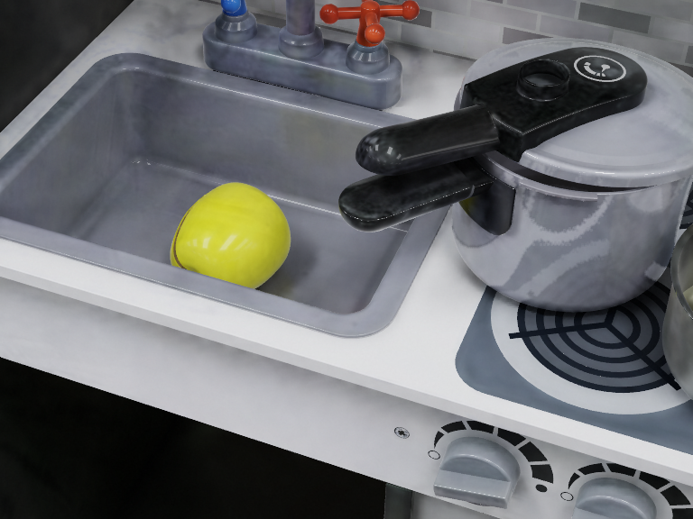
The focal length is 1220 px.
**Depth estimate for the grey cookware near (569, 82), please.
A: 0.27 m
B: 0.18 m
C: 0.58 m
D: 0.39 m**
C

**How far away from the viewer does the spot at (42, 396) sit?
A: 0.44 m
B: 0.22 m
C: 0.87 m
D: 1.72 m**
C

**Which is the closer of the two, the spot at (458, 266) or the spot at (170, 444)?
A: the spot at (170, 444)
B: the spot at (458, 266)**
B

